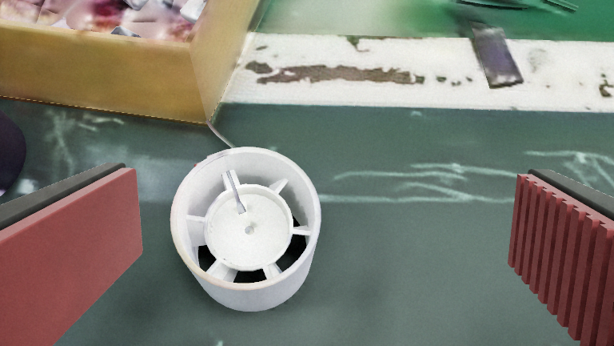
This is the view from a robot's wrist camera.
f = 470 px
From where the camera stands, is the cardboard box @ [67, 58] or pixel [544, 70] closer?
The cardboard box @ [67, 58]
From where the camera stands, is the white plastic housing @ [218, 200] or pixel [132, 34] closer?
The white plastic housing @ [218, 200]
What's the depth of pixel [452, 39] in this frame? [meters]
0.286 m
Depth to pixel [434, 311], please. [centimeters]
22.2 cm
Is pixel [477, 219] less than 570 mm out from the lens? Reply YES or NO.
YES
